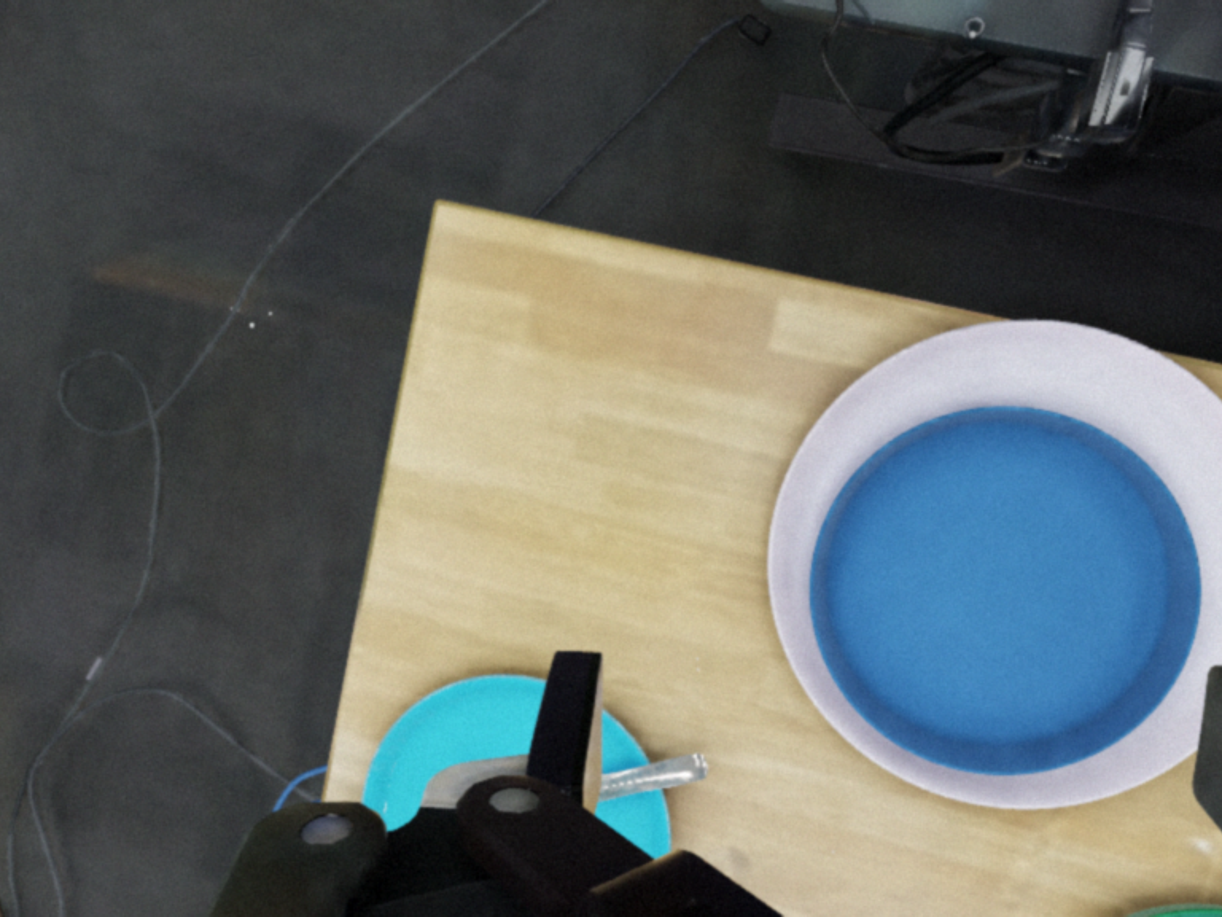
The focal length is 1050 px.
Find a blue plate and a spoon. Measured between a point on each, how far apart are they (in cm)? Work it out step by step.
Blue plate: at (1019, 529), depth ≈ 53.2 cm
Spoon: at (678, 766), depth ≈ 55.9 cm
Offset across the image ≈ 21.4 cm
Depth offset = 55.9 - 53.2 = 2.7 cm
Distance = √(offset across the image² + depth offset²) = √(21.4² + 2.7²) = 21.6 cm
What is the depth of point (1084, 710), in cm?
53.6
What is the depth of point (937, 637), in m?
0.54
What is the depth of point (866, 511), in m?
0.54
